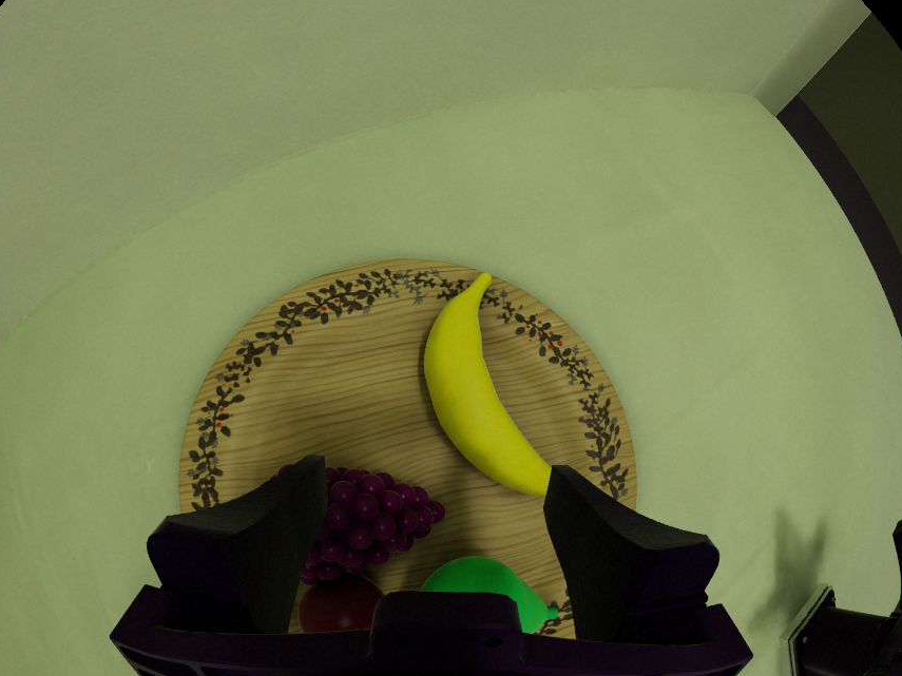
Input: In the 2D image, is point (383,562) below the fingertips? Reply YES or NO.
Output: YES.
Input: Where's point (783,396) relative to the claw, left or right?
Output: Looks like right.
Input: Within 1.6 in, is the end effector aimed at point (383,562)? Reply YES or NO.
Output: NO
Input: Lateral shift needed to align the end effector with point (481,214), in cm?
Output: It comes to 3 cm to the right.
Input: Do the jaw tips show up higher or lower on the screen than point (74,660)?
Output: In the photo, the jaw tips appear higher than point (74,660).
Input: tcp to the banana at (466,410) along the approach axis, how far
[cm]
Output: 7 cm along the approach axis.
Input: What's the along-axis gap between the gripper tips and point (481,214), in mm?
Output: Estimated 200 mm.
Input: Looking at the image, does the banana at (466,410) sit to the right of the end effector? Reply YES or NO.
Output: YES
